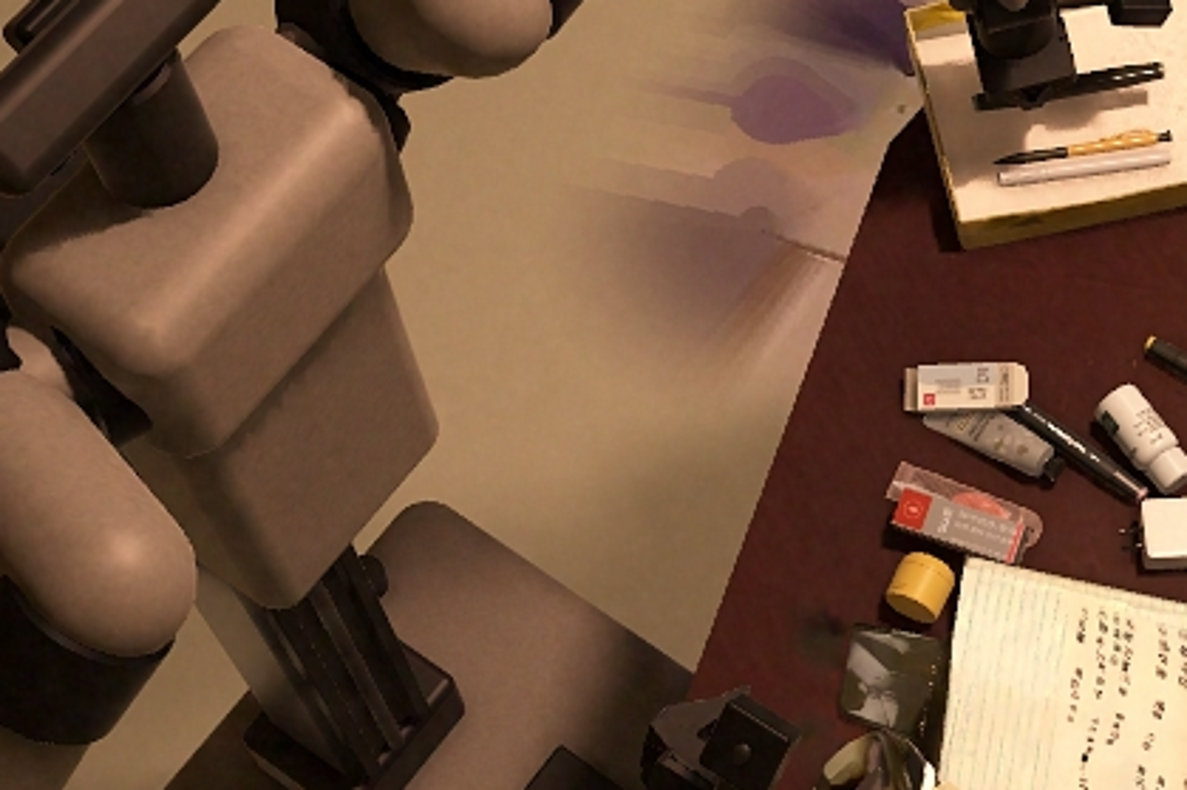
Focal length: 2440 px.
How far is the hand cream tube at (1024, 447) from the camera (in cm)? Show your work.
True size ~ 9.3 cm
Edges: (951, 413), (1065, 467)
Size in the image = sqrt((1065 - 951)**2 + (467 - 413)**2) = 126 px
Distance from the camera = focal length * true size / size in the image = 2440 * 9.3 / 126 = 180.1 cm
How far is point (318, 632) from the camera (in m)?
1.931
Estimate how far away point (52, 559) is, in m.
1.127
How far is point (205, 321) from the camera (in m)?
1.192
